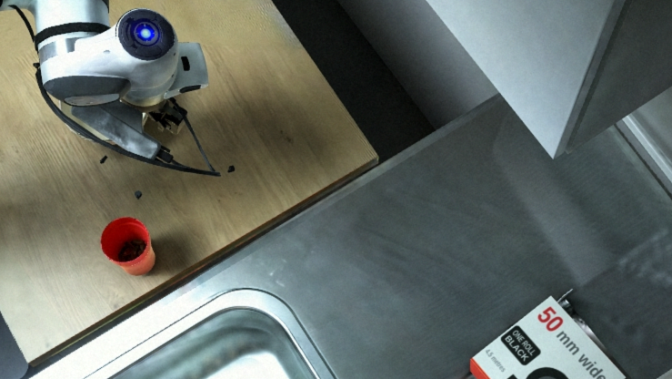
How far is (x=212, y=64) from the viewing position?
1908 mm

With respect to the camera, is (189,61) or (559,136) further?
(189,61)

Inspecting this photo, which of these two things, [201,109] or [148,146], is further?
[201,109]

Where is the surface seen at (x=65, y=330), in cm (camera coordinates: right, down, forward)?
(-42.7, 22.1, 175.7)

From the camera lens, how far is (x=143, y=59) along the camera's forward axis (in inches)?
55.34

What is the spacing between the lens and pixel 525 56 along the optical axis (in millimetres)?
1231

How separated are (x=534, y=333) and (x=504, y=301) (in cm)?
11.1

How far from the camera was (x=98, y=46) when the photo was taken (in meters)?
1.412

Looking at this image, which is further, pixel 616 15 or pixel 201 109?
pixel 201 109

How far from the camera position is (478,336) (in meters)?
1.743

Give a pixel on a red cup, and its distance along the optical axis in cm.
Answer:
(118, 226), 172.5 cm

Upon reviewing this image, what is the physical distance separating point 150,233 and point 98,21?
45.9 centimetres

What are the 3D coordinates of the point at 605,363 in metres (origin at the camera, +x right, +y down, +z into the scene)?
(0.396, 0.255, 1.628)

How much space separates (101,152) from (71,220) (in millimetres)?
124

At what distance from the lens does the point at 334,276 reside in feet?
5.846

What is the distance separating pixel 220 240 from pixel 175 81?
34.3 centimetres

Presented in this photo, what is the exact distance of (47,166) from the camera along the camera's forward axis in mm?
1852

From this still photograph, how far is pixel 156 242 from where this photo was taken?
1.802 meters
